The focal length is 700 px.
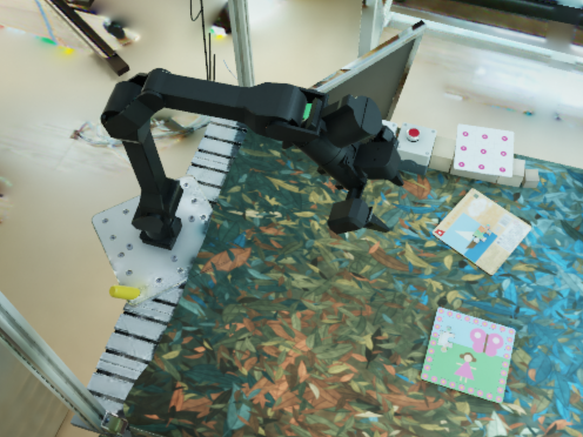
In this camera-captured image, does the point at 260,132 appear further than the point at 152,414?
No

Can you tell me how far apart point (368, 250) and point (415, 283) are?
4.48 inches

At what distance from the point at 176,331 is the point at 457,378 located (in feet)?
1.71

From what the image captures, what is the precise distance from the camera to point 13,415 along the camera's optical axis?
1.68 m

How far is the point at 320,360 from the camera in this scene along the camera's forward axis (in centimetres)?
127.3

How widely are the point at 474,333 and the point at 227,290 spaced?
1.549ft

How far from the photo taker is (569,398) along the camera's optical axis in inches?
48.25

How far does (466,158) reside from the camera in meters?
1.44

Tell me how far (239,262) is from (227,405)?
0.919 feet

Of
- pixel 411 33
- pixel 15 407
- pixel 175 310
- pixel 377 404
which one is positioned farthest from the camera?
pixel 411 33

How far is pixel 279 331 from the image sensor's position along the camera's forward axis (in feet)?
4.27

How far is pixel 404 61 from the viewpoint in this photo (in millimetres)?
1975

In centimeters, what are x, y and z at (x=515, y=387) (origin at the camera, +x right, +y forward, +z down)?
(40.0, 123.9, 30.1)

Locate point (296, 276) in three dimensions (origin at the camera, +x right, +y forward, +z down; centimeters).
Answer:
(1.0, 136.1, 11.3)

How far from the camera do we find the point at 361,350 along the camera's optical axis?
1.28 meters

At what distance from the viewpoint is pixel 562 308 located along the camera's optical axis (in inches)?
51.79

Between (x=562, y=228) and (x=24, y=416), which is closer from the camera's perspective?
(x=562, y=228)
